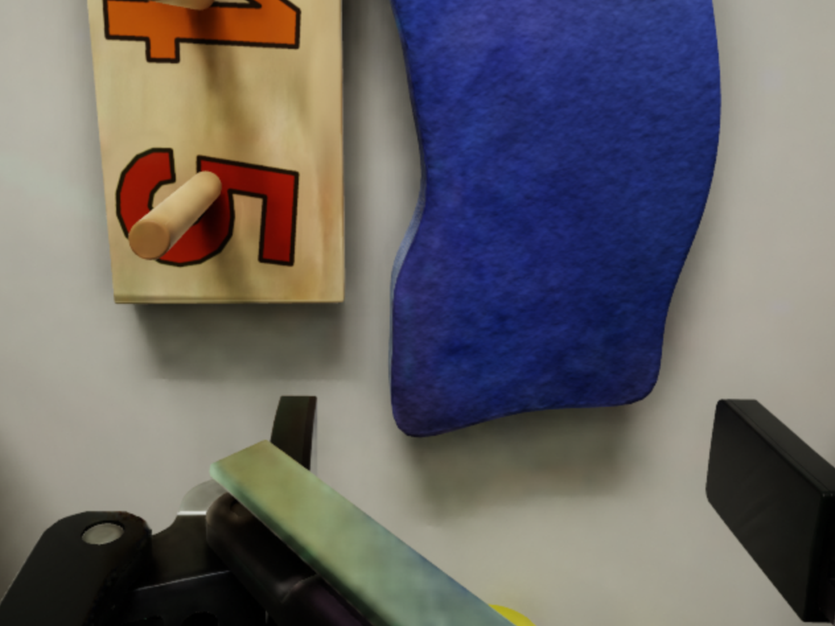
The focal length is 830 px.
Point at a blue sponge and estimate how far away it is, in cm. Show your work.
Position in the image: (613, 112)
Opposite edges: (421, 169), (716, 162)
Size in pixels = √((716 - 421)² + (169 - 162)²) = 295 px
True size ≈ 6.3 cm
Depth = focal length · true size / size in pixels = 830 · 6.3 / 295 = 17.7 cm
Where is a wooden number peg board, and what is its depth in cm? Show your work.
Position in the image: (230, 115)
Opposite edges: (96, 97), (343, 94)
Size in pixels = √((343 - 96)² + (97 - 94)²) = 247 px
True size ≈ 5.3 cm
Depth = focal length · true size / size in pixels = 830 · 5.3 / 247 = 17.8 cm
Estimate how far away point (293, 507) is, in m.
0.10
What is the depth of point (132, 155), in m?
0.18
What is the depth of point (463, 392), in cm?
19.1
